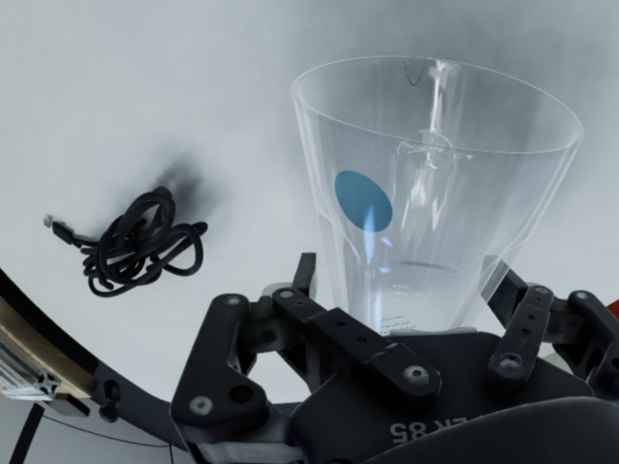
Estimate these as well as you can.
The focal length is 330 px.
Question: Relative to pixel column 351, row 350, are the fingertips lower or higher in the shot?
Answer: higher

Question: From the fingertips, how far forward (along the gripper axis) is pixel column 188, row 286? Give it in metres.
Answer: 0.039

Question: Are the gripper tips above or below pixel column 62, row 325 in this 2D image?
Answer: above

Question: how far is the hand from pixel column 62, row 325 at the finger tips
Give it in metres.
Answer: 0.405

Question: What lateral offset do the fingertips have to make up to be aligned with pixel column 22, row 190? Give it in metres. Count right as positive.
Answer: -0.288

